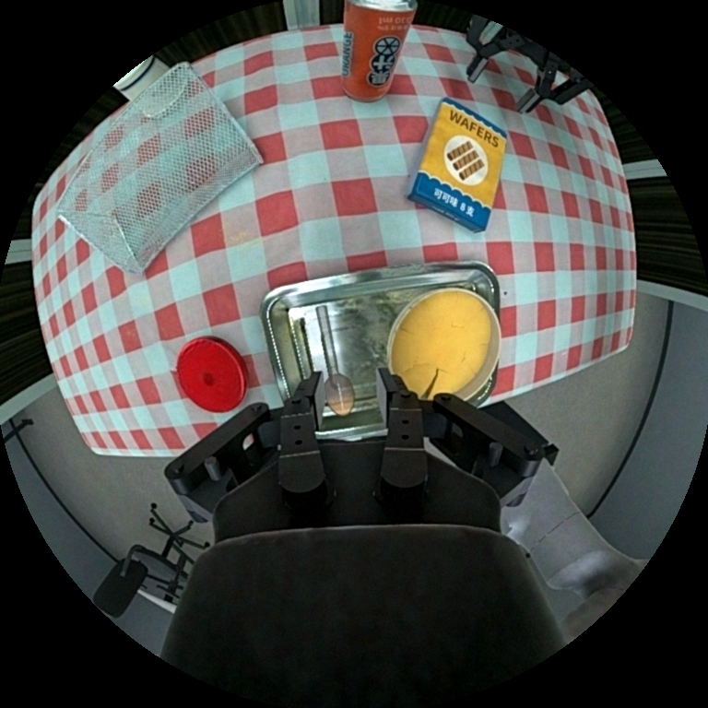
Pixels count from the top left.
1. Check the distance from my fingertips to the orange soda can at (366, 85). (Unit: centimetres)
29.1 cm in a straight line.
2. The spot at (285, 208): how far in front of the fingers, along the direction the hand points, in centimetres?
It's 11.4 cm.
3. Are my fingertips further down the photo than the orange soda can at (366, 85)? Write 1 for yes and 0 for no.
1.
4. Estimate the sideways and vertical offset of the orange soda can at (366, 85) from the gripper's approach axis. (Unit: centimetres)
You'd move 1.7 cm to the right and 28.0 cm up.
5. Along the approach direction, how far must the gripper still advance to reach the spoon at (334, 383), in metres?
Looks like 0.116 m.
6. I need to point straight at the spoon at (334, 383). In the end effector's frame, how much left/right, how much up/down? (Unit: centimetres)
The alignment correction needed for the spoon at (334, 383) in the end effector's frame is 1.7 cm to the left and 5.0 cm down.
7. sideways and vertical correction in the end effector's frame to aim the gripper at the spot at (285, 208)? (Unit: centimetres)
To line the gripper up with the spot at (285, 208) in its own frame, it should move 6.5 cm to the left and 14.1 cm up.
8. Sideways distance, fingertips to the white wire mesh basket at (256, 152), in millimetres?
About 90 mm to the left, I think.
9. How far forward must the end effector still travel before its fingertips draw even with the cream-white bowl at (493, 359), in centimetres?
Close to 6.9 cm.
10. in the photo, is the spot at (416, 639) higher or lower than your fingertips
In the photo, the spot at (416, 639) appears lower than the fingertips.
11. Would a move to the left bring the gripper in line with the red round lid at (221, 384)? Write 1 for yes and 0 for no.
1
